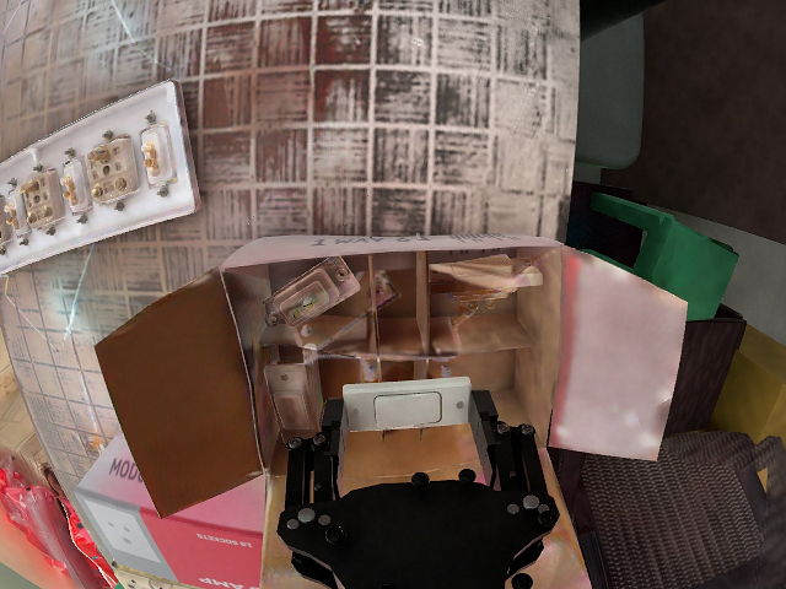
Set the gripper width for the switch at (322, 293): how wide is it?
Approx. 0.023 meters.
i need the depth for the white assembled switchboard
Approx. 0.189 meters.
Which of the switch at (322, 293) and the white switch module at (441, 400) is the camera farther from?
The switch.
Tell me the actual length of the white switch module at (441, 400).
Approx. 0.056 meters.
